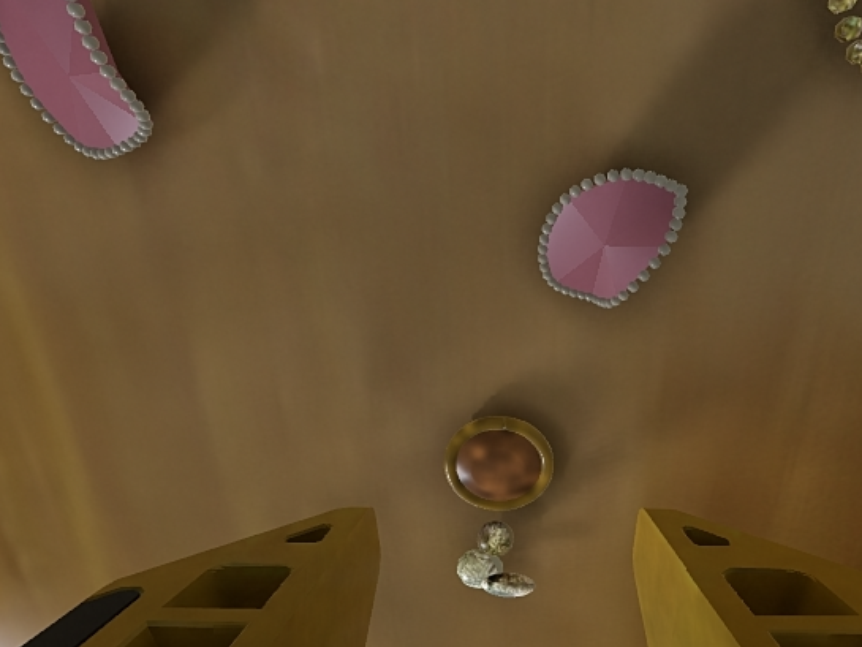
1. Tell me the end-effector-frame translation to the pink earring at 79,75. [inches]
2.7 inches to the left, 2.7 inches up, 1.1 inches forward
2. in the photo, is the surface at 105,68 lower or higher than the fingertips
higher
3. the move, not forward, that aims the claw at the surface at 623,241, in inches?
0.8 inches to the right, 1.7 inches up
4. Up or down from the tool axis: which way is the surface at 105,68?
up
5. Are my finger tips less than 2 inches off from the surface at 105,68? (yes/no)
no
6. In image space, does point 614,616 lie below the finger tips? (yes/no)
yes
